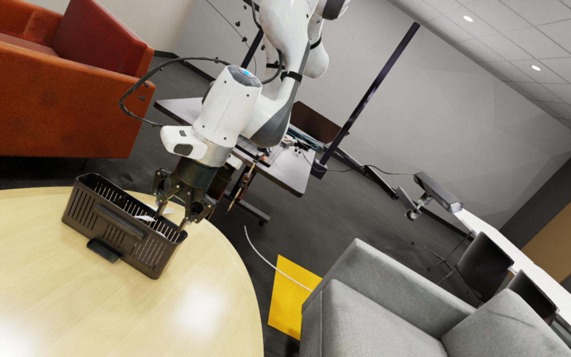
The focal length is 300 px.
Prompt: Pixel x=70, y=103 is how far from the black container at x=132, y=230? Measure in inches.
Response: 39.2 inches

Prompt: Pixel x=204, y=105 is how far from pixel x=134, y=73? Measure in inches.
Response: 48.0 inches

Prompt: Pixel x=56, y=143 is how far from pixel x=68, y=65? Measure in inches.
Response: 14.5 inches

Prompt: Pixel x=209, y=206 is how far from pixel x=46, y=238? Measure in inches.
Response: 13.4 inches

